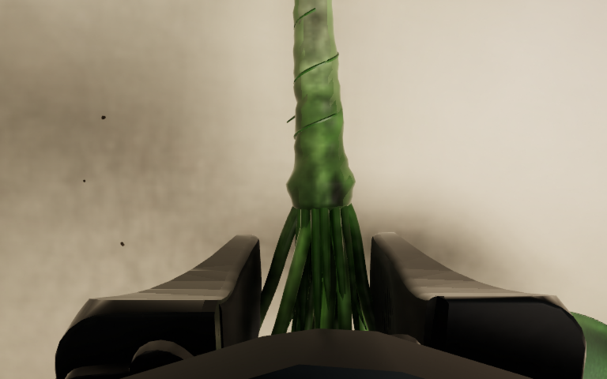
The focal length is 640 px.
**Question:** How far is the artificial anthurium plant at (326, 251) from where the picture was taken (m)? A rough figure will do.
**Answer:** Approximately 0.15 m.

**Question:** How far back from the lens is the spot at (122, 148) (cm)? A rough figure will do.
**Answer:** Approximately 22 cm.

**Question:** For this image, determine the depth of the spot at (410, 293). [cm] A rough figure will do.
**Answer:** Approximately 11 cm.

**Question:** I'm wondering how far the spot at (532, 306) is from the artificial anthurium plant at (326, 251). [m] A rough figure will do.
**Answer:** Approximately 0.06 m.

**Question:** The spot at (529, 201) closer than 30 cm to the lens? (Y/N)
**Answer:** Y.

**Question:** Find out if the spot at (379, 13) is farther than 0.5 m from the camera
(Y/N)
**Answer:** N.

